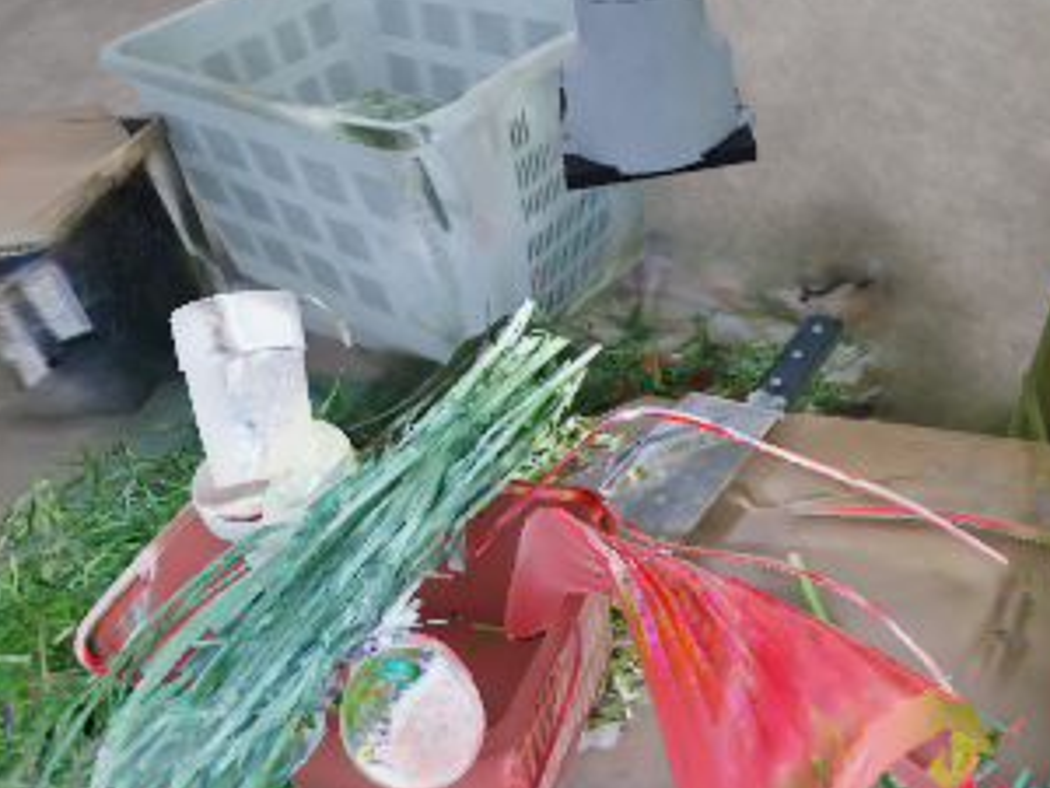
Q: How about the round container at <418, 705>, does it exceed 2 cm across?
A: Yes
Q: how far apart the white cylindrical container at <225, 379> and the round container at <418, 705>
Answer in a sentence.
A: The real-world distance between the white cylindrical container at <225, 379> and the round container at <418, 705> is approximately 20.4 cm.
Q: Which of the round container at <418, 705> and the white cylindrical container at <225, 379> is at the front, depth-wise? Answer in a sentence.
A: Between the white cylindrical container at <225, 379> and the round container at <418, 705>, the nearer to the camera turns out to be the round container.
